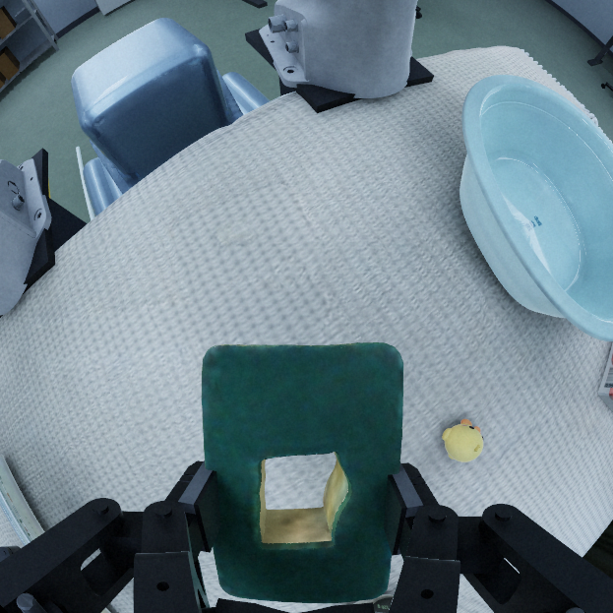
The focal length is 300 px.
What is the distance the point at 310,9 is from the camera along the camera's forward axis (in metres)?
0.186

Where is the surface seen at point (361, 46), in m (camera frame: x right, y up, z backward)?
(0.052, 0.249, -0.210)

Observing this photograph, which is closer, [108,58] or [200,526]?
[200,526]

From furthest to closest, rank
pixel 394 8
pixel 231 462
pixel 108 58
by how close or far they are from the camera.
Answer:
pixel 108 58
pixel 394 8
pixel 231 462

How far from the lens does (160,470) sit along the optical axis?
8.56 inches

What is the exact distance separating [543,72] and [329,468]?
0.702 m

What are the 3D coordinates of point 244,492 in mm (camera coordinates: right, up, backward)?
(-21, -63, -88)

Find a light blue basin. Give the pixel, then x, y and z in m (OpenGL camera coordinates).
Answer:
(569,226), at (0.306, 0.090, -0.248)

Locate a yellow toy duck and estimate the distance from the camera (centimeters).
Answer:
[467, 441], 18.9 centimeters

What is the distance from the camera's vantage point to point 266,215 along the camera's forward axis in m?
0.253

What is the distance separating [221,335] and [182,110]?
0.343m

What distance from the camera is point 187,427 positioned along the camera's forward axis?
0.225m

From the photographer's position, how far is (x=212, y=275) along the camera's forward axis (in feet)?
0.803

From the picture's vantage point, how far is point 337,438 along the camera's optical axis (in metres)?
0.090

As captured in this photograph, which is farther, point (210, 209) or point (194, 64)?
point (194, 64)

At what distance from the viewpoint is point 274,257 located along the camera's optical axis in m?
0.247

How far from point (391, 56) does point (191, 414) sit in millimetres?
387

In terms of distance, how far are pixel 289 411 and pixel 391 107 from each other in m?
0.328

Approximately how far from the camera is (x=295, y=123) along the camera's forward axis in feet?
0.887
